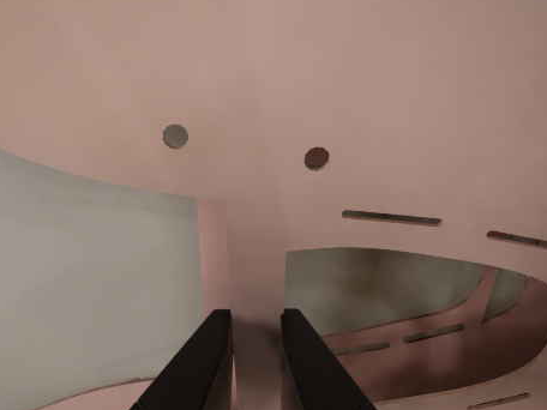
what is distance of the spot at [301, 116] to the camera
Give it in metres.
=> Approximately 0.092 m.
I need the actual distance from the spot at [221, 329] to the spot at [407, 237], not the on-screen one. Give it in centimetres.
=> 4.0 cm or so.
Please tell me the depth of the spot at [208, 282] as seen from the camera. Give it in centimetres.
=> 14.0 cm from the camera.
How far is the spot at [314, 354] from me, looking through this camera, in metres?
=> That's 0.097 m.
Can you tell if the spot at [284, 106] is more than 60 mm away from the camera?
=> yes
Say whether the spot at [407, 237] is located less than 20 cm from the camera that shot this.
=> yes
